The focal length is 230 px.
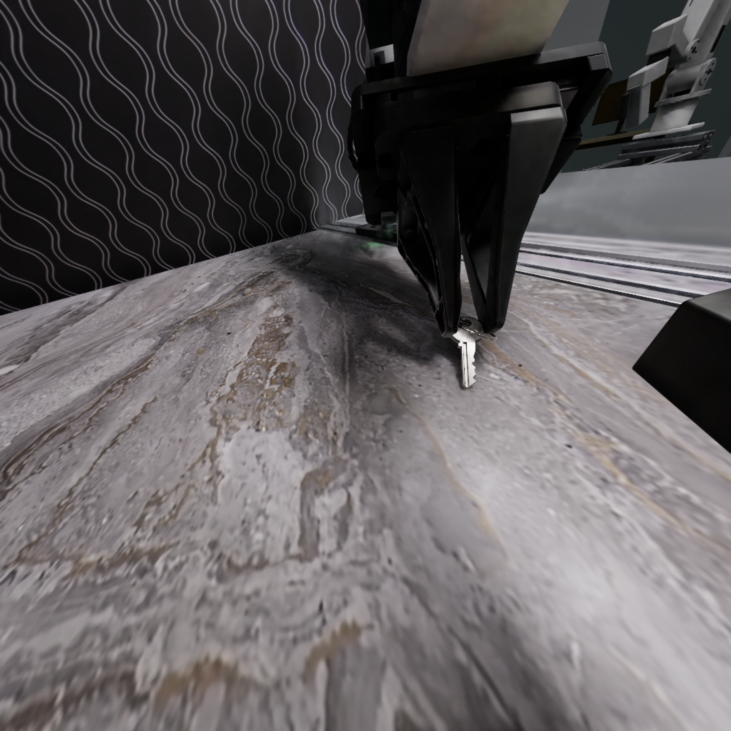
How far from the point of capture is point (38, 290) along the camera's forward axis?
411 mm

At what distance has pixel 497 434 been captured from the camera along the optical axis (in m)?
0.08

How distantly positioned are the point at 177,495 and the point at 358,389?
3.13 inches

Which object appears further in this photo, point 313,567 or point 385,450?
point 385,450

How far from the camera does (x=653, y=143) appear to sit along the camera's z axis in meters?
0.57

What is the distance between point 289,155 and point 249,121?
3.02 inches

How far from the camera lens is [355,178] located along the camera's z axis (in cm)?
54.9

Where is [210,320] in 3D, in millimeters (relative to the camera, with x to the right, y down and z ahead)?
(-141, -41, 212)

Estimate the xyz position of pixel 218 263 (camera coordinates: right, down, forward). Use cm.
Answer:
(-25.6, -17.7, 40.7)

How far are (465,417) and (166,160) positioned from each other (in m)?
0.61

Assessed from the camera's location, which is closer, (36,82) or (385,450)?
(385,450)

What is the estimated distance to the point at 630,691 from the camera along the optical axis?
4.2 cm

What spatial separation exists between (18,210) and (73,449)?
21.19 inches

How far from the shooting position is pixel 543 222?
269 mm

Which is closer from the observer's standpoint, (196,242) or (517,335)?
(517,335)

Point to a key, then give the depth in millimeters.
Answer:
[470, 325], 117 millimeters

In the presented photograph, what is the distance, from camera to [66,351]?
208mm

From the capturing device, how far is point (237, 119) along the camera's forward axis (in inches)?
16.25
